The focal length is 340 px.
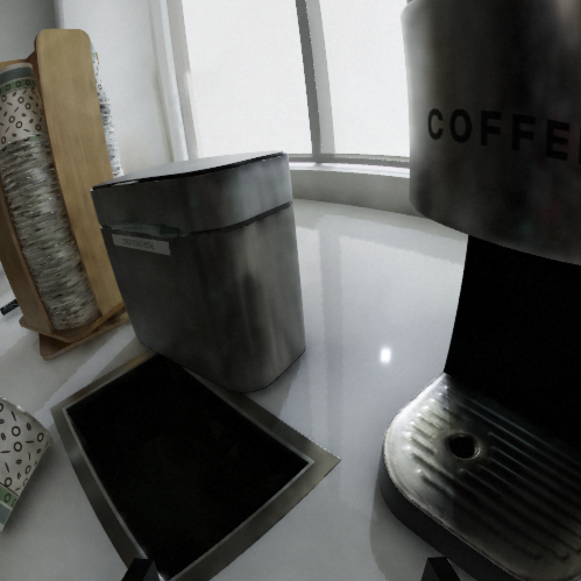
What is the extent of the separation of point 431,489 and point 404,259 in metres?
0.476

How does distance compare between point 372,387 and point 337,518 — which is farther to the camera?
point 372,387

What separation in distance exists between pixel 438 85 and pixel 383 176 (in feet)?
2.724

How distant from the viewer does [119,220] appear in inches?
12.52

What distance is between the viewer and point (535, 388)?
204 millimetres

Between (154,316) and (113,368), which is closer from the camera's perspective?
(154,316)

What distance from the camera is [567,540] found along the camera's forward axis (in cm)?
11.6

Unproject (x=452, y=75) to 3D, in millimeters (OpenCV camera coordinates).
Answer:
(53, -73, 88)

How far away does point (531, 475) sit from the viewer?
16.7cm

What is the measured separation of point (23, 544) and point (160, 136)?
6.245 ft

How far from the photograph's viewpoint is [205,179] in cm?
23.4

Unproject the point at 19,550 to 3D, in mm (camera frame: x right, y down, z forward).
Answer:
(-237, 215, 159)

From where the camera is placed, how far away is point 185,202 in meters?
0.244

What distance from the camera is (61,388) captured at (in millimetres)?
357

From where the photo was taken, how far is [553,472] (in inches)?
6.46

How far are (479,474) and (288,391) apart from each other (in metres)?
0.201

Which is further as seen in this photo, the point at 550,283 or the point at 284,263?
the point at 284,263
